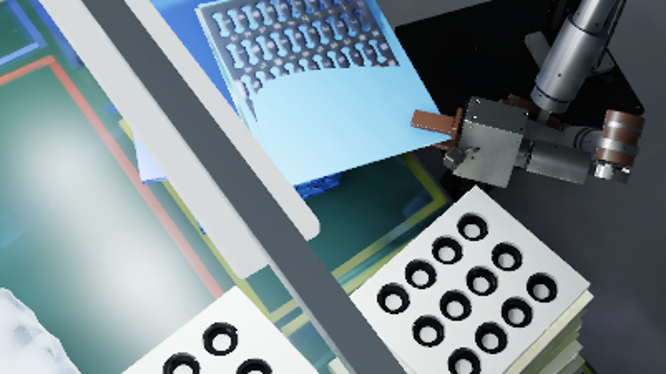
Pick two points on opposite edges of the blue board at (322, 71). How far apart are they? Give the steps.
Real size ~ 26.7 cm
Endpoints: (237, 108), (398, 40)
Apparent size = sqrt((398 - 237)**2 + (108 - 40)**2) = 175 px
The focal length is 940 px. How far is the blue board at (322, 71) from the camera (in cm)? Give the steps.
Depth = focal length * real size / apparent size = 940 * 26.7 / 175 = 143.4 cm
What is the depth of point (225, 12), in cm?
139.4
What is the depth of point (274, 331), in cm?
126.8
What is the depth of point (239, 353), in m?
1.25
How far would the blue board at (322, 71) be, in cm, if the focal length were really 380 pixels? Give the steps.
Depth = focal length * real size / apparent size = 380 * 26.7 / 175 = 58.0 cm
